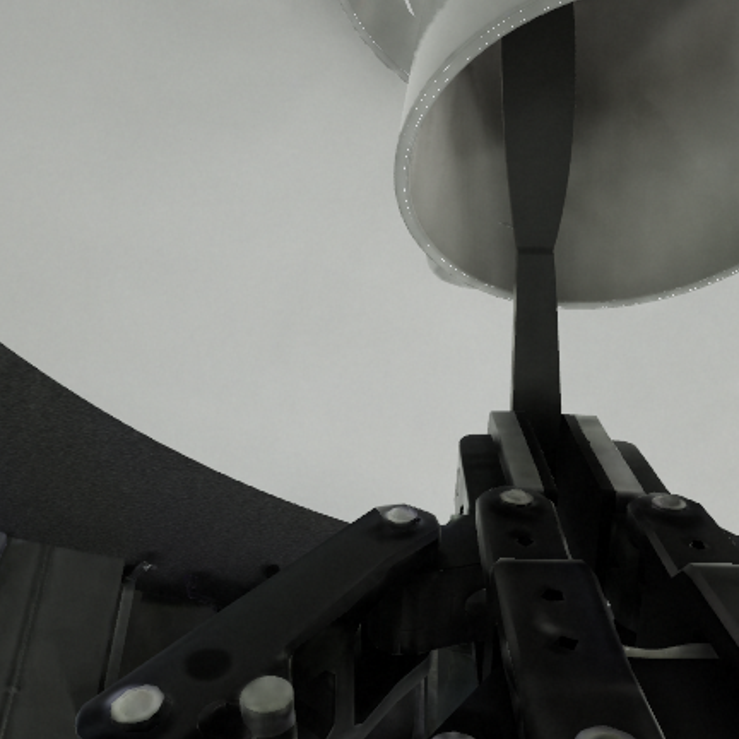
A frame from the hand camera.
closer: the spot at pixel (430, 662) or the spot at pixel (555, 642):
spot at pixel (555, 642)
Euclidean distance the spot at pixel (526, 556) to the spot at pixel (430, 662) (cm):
3
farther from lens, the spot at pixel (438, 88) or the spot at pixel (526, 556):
spot at pixel (438, 88)
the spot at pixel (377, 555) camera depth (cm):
11
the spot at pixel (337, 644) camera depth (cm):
10
